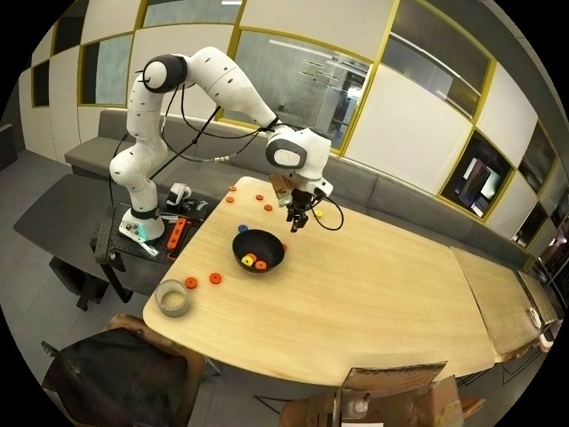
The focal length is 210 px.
> Which one is farther, camera-wise: the black bowl at pixel (267,250) or the spirit level at pixel (179,224)?
the spirit level
> Which one is farther, camera-wise: pixel (137,87) or pixel (270,275)?
pixel (270,275)
> Which one is farther, camera-wise: the grey tape roll at pixel (167,312) or pixel (159,225)?
pixel (159,225)
